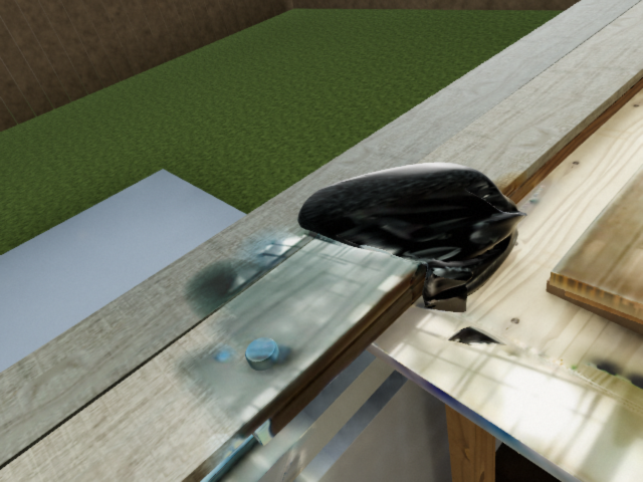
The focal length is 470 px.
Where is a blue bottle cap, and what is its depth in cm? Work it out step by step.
Location: (263, 356)
Endpoints: (247, 361), (277, 346)
Apparent size = √((277 - 247)² + (361 - 346)²) = 34 px
True size ≈ 3.1 cm
Distance = focal length · true size / apparent size = 470 · 3.1 / 34 = 42.9 cm
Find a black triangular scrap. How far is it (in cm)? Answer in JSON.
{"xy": [466, 337], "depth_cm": 47.3}
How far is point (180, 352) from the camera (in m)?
0.487
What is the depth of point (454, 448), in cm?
70.7
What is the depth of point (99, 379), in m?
0.482
